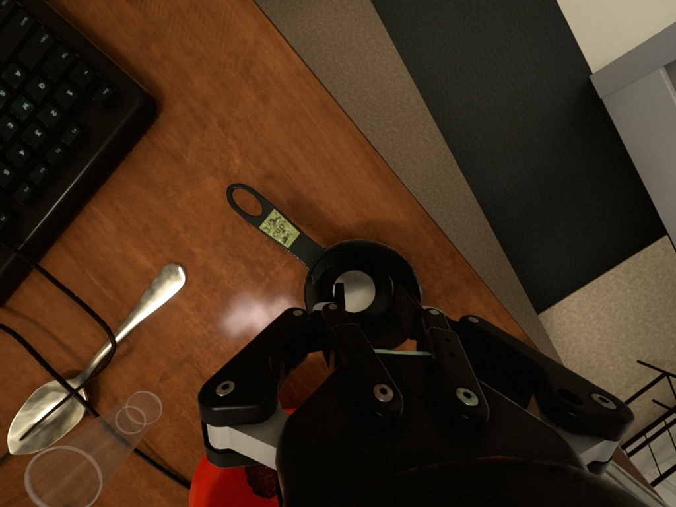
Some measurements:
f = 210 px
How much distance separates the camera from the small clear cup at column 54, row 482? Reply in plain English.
Around 6 inches.
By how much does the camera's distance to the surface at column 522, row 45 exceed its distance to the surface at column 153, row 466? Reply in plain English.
by 28 inches
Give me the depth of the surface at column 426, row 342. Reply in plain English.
About 4 inches.
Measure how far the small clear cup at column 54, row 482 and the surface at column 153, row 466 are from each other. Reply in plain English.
Best guess: 3 inches.
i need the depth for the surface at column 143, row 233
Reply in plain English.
Looks like 7 inches.
